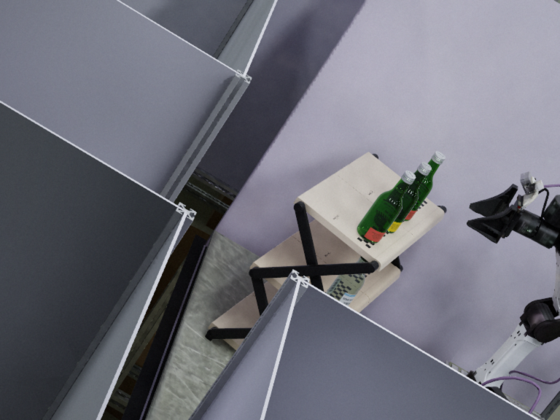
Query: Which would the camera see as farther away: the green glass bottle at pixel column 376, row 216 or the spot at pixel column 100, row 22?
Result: the green glass bottle at pixel column 376, row 216
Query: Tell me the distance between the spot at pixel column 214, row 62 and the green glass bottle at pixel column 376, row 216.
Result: 0.95 m
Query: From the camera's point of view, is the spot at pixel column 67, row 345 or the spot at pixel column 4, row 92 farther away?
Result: the spot at pixel column 4, row 92
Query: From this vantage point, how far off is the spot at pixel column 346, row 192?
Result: 4.07 m
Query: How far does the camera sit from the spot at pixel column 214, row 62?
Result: 3.04 m
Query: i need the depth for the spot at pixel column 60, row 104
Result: 3.12 m
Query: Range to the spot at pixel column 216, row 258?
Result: 4.41 m
